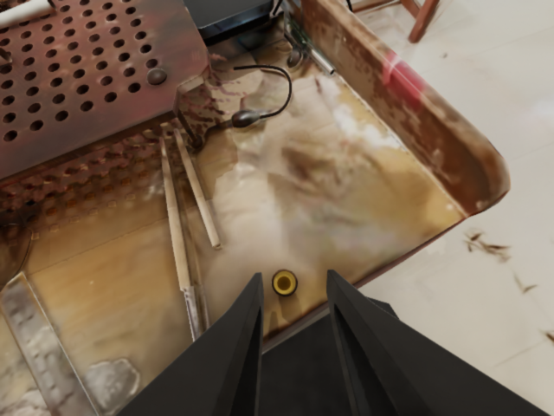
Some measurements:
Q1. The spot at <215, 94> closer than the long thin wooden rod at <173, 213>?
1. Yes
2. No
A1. 2

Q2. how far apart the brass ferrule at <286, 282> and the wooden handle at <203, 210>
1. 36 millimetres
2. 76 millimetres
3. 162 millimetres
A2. 2

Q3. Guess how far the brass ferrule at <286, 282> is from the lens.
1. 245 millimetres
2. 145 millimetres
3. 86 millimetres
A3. 2

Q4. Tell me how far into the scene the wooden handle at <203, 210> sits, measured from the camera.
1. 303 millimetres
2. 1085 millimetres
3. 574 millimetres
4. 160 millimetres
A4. 4

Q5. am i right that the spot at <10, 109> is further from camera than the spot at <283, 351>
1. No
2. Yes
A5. 1

